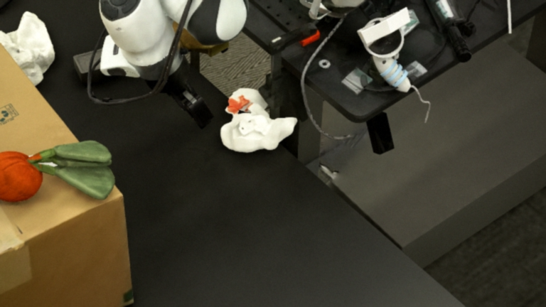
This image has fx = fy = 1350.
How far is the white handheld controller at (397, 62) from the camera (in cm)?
219.8
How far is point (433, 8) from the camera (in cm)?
232.2
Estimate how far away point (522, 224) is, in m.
3.143
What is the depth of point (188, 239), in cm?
218.8
